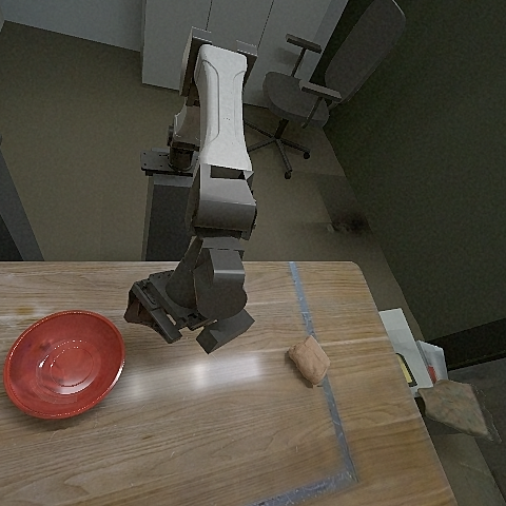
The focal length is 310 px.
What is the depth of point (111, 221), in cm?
168.3
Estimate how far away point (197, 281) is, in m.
0.350
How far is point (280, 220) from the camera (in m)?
2.110
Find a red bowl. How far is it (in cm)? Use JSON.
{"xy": [90, 364], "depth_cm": 53.0}
